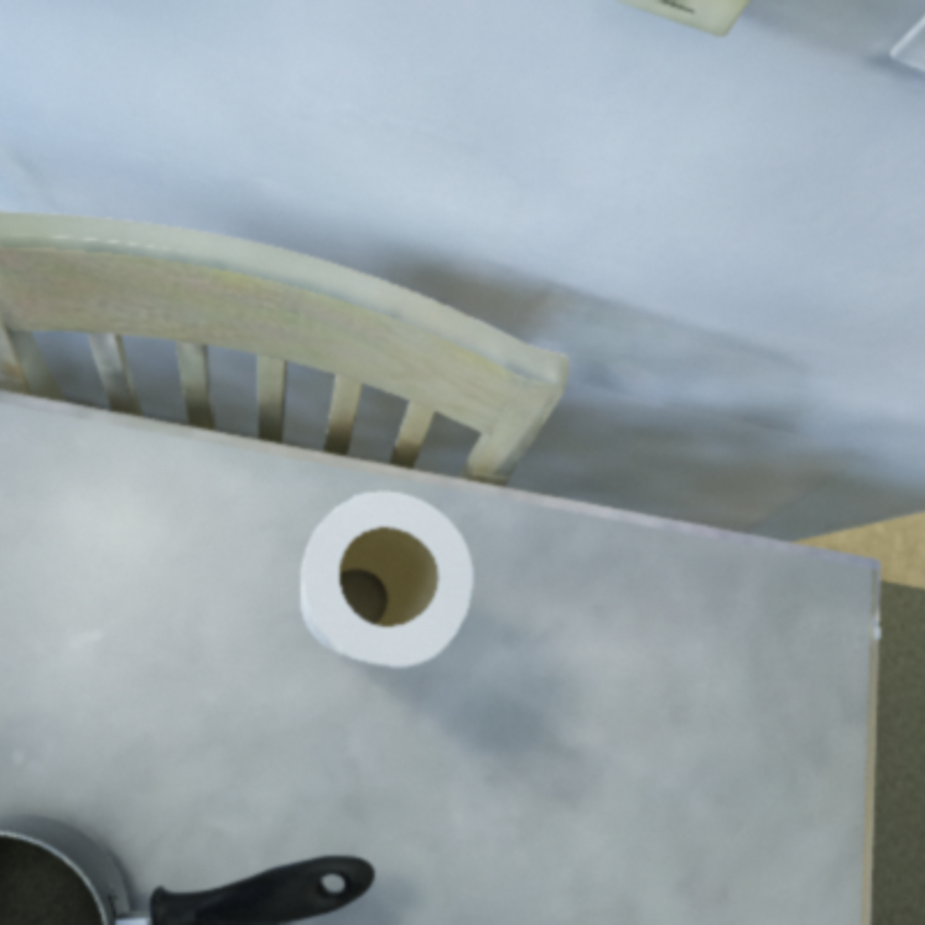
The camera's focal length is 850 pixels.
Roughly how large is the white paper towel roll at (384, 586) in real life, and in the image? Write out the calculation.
True span ≈ 8.1 cm
Opposite edges: (366, 661), (408, 495)
Apparent span = √((408 − 366)² + (661 − 495)²) = 171 px
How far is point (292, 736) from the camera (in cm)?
63.8
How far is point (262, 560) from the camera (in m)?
0.66
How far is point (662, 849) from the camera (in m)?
0.69
